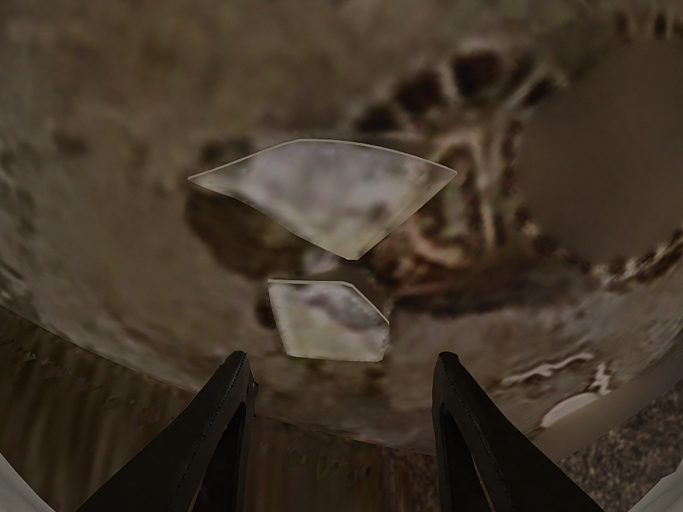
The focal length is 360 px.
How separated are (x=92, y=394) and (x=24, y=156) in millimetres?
88

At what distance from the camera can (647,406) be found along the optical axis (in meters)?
0.16

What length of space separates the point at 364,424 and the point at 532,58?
15.0 cm

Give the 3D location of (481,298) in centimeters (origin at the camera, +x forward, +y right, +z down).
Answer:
(11.8, 4.8, 1.5)

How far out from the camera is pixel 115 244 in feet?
0.29

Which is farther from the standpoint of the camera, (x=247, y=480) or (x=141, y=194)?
(x=247, y=480)

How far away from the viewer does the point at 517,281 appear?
11.3 cm

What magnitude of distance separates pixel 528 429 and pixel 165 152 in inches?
8.05

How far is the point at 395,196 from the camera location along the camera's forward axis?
0.264 feet

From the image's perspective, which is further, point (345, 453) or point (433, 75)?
point (345, 453)

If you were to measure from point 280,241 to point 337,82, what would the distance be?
4.2 cm

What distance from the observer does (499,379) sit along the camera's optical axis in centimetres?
13.3

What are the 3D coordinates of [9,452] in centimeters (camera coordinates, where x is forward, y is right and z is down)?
(7.1, -11.1, 6.5)

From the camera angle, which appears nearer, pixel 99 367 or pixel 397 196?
pixel 397 196

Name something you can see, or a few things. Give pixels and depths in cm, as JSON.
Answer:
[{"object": "pale flat fragment", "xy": [345, 319], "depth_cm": 10.5}]

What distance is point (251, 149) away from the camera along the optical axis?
0.08 metres

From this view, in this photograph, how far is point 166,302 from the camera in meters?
0.10

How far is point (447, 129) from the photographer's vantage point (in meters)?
0.08
